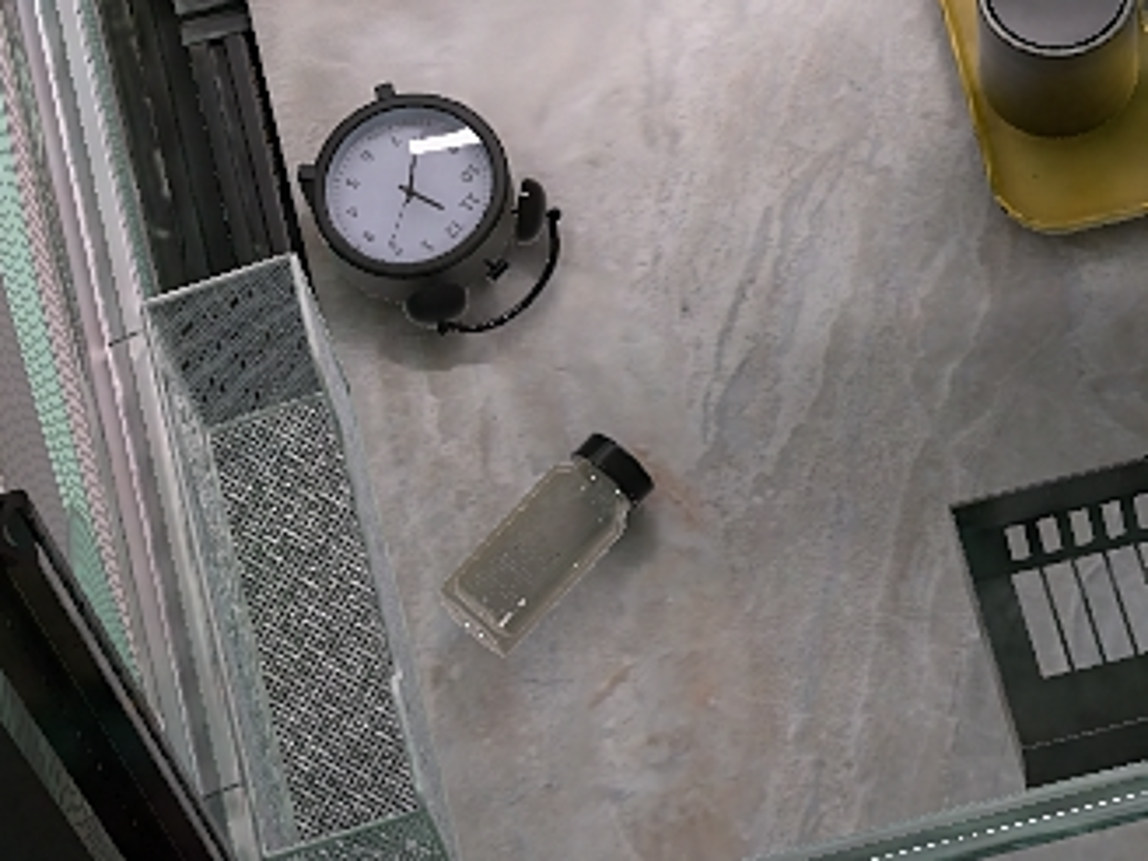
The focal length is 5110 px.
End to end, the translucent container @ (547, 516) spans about 0.1 metres.
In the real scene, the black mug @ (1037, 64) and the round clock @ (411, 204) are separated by 0.3 metres, point to point.
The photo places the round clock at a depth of 2.6 metres.
